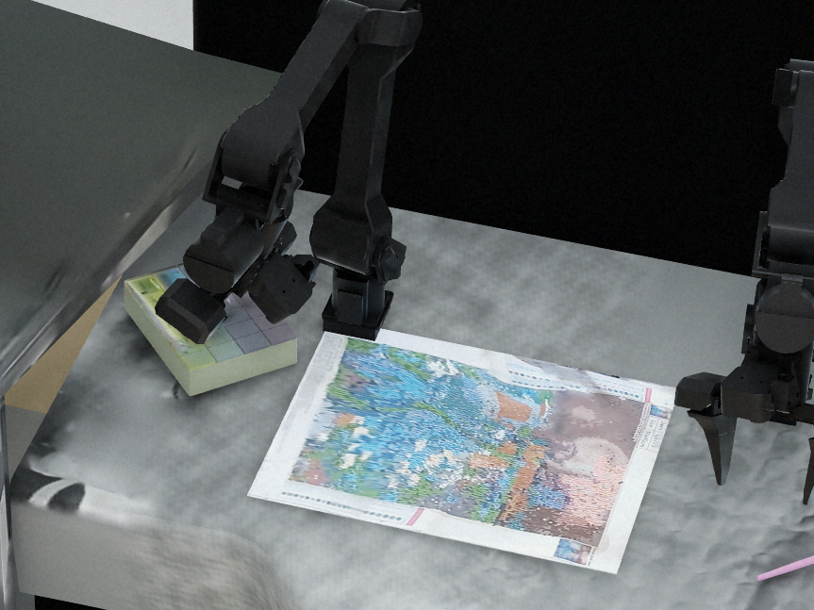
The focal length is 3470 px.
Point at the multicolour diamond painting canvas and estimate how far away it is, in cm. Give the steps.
Position in the image: (452, 441)
Edge pixels: (289, 405), (647, 481)
Size in pixels = √((647 − 289)² + (481 − 405)²) = 366 px
True size ≈ 38.6 cm
Depth = focal length × true size ÷ size in pixels = 3470 × 38.6 ÷ 366 = 366.0 cm
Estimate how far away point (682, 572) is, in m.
3.483
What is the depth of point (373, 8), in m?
3.520
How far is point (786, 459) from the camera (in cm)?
360.6
